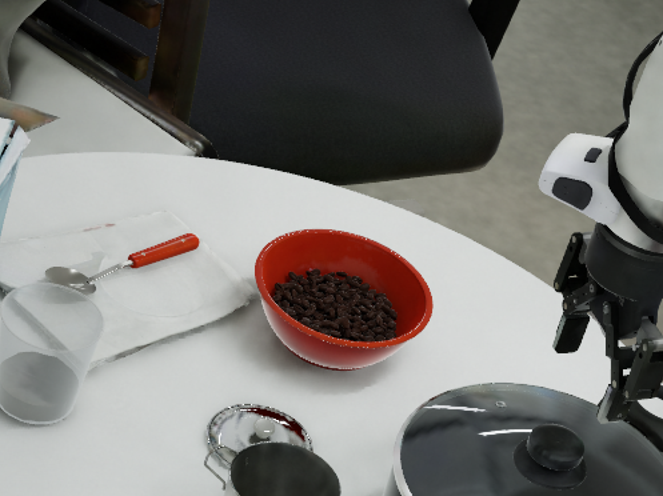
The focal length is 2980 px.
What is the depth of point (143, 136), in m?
3.070
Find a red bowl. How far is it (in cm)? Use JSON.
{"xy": [284, 252], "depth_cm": 267.3}
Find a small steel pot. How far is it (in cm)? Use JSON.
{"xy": [279, 479], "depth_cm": 246.3}
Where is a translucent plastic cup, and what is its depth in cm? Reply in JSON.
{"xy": [31, 368], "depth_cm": 243.5}
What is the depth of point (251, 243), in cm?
274.6
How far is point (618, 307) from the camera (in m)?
2.267
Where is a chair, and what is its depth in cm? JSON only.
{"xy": [174, 56], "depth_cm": 309.5}
